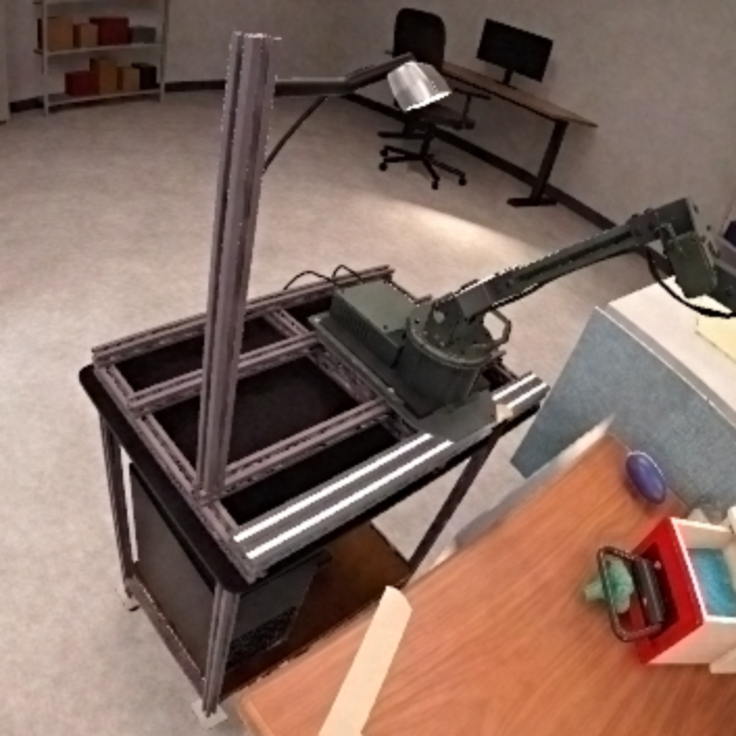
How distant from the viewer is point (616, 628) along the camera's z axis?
428 mm

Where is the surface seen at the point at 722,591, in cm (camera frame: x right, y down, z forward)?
(38.4, 20.6, 47.5)

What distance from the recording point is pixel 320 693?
1.185ft

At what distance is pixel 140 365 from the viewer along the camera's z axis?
0.64 metres

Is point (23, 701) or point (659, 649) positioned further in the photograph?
point (23, 701)

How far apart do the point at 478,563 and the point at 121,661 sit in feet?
2.64

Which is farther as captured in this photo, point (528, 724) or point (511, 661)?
point (511, 661)

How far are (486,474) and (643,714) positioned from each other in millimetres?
1189

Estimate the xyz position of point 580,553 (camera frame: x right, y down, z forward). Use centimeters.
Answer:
(23.1, 18.4, 54.1)

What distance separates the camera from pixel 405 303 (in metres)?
0.71

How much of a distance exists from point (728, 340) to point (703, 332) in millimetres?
93

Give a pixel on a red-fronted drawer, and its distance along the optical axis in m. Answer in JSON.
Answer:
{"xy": [659, 628], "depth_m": 0.435}

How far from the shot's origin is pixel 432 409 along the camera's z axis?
614mm

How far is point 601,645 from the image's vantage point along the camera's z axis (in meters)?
0.46

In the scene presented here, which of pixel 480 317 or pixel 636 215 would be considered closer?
pixel 636 215

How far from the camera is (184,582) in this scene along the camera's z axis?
2.270 ft

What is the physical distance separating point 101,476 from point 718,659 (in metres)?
1.29

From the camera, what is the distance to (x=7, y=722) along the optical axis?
71.9 centimetres
